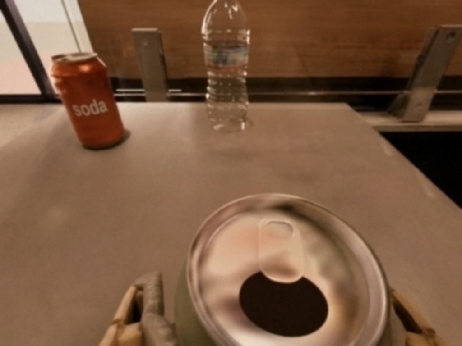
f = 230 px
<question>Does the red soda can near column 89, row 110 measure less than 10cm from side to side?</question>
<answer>Yes</answer>
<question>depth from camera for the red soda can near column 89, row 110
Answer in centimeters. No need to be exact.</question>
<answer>31cm</answer>
